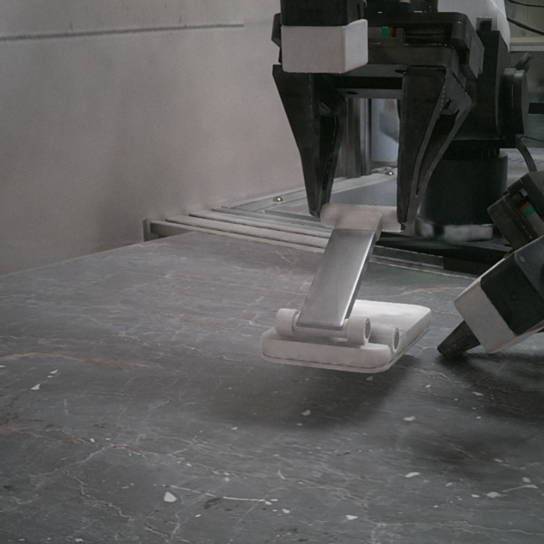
- How far off is the white plastic holder located at (356, 348) from whoever took this picture?
- Looks like 19.9 inches.
- Out of pixel (214, 207) and pixel (69, 466), which one is the farther away?
- Pixel (214, 207) is farther.
- How far away from the viewer does pixel (229, 163) sit?
- It's about 42.1 inches away.
- Identify the one closer to the camera: pixel (439, 50) or pixel (191, 229).
- Pixel (439, 50) is nearer.
- Distance of pixel (506, 262) from the lens?
- Estimated at 18.2 inches.
- What's the z-distance of pixel (219, 265) from the camera?
- 32.5 inches or so.
- How far do you reckon pixel (219, 265) is from the white plastic holder located at (356, 348)?
- They're about 13.1 inches apart.
